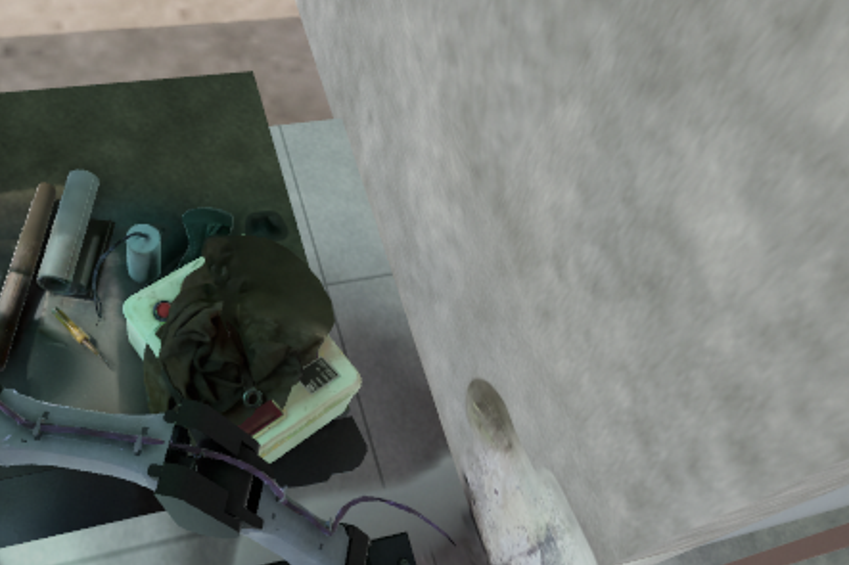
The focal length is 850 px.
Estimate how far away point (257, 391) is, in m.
1.110
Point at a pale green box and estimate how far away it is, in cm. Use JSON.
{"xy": [328, 372], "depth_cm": 115.3}
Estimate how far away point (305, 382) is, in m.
1.141
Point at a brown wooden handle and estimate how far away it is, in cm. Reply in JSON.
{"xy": [18, 284], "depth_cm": 121.0}
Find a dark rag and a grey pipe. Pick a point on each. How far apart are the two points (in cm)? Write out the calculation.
Dark rag: pixel (244, 267), depth ≈ 118.7 cm
Grey pipe: pixel (75, 211), depth ≈ 126.3 cm
Difference in the image plane ≈ 27.1 cm
Depth difference = 126.3 - 118.7 = 7.6 cm
Straight-line distance = sqrt(difference in the image plane^2 + depth difference^2) = sqrt(27.1^2 + 7.6^2) = 28.1 cm
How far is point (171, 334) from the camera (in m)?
1.091
